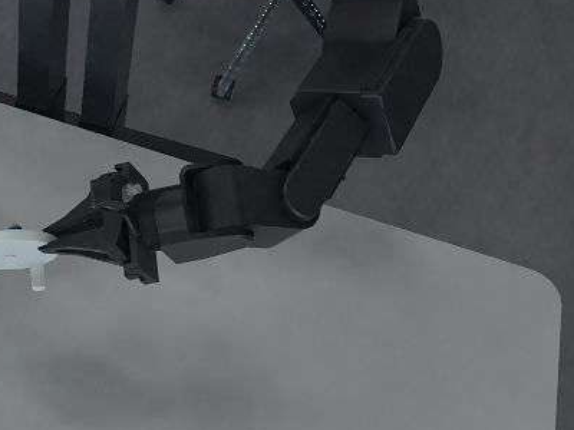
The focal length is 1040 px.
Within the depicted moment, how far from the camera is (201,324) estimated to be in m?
1.128

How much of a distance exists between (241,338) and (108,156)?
290 millimetres

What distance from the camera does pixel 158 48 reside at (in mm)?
2482

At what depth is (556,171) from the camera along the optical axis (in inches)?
98.07

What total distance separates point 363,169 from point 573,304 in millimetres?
537

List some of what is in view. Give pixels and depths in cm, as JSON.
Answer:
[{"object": "white teaching clock", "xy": [22, 250], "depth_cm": 96.0}]

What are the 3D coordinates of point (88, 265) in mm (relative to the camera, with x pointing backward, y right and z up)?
(-1145, -219, -56)

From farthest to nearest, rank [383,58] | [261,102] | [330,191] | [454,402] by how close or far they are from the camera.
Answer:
[261,102] > [454,402] > [383,58] > [330,191]

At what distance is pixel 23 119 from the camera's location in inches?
49.57

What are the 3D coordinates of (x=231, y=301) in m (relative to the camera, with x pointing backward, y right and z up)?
(-1.155, -0.061, -0.096)

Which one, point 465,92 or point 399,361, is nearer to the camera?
point 399,361

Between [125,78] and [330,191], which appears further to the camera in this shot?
[125,78]

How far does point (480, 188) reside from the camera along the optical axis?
2403 mm

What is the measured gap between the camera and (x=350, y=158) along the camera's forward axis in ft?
3.341

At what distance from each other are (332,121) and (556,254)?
143.6 centimetres

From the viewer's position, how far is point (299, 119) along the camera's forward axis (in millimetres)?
1059

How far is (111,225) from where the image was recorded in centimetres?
92.6

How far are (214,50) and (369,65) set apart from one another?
1.510m
